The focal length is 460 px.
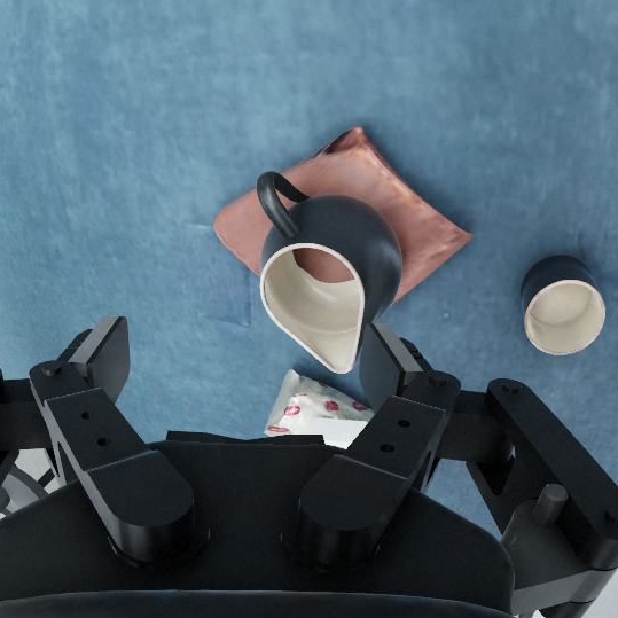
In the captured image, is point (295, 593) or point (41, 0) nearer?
point (295, 593)

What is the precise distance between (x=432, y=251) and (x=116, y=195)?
0.917 ft

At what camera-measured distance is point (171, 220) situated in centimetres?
37.8

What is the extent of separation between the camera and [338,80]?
27.6 cm

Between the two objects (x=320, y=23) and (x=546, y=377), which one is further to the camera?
(x=546, y=377)

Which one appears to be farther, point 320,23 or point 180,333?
point 180,333

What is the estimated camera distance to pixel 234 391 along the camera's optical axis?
0.463 metres

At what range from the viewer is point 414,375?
0.118 meters

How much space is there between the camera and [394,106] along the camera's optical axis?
0.900 feet

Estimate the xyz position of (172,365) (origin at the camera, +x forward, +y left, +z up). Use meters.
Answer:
(0.475, 0.145, -0.062)

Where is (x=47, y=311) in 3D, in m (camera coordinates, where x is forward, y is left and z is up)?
(0.514, 0.327, -0.009)

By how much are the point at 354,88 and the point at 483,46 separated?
0.294ft

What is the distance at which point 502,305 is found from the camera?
1.058ft

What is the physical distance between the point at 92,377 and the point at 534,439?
0.105 meters

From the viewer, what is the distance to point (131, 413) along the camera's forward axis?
557mm

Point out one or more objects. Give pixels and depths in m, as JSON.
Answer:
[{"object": "black pitcher", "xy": [309, 223], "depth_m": 0.254}, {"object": "small black cup", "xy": [561, 322], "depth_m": 0.307}]

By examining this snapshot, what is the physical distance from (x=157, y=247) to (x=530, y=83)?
0.330 meters

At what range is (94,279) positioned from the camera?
450 mm
